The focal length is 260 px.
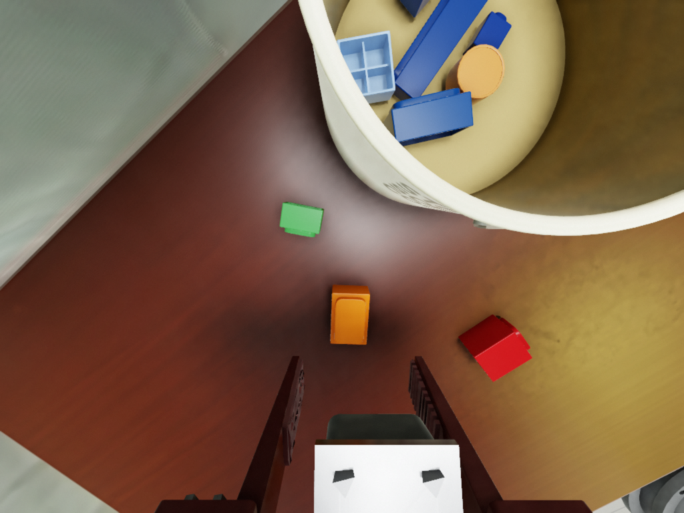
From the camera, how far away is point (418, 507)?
0.047 meters

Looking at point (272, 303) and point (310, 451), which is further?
point (310, 451)

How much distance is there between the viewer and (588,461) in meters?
0.289

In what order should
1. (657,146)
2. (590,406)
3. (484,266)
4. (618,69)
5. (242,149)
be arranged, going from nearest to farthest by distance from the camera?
(657,146) → (618,69) → (242,149) → (484,266) → (590,406)

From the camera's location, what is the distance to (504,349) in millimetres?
216

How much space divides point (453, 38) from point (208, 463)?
17.17 inches

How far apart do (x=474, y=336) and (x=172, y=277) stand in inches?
10.75

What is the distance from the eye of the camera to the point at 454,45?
0.529ft

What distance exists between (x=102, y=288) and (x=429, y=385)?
0.913ft

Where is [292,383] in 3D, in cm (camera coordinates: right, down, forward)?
(-2.4, 6.1, 12.6)

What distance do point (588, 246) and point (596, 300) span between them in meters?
0.054

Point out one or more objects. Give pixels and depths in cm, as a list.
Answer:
- green toy brick (305, 220): 20.3 cm
- orange toy brick (348, 318): 21.7 cm
- red toy brick (508, 345): 21.5 cm

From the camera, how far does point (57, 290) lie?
233 millimetres

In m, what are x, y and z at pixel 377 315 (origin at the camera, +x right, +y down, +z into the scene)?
(0.032, 0.055, 0.242)

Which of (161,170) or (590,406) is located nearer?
(161,170)

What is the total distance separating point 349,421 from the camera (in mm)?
62

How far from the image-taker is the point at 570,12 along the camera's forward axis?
0.542 feet

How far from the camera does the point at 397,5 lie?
16.9 centimetres
